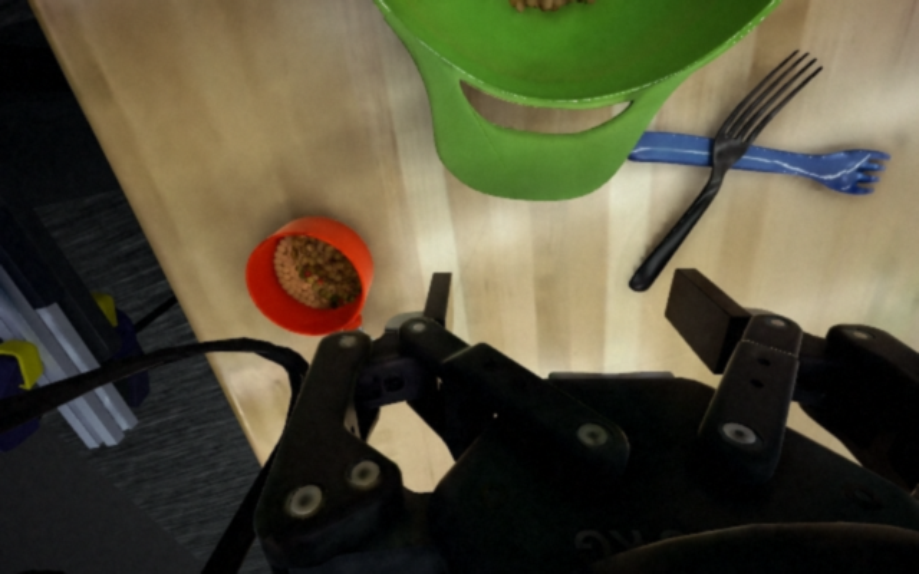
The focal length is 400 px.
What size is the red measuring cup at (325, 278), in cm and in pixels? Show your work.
Actual size ≈ 7.6 cm
Opposite edges: (245, 278), (371, 278)
Size in the image = 371 - 245 = 126 px
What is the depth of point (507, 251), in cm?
28.2
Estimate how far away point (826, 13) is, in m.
0.22
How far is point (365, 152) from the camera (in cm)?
25.2
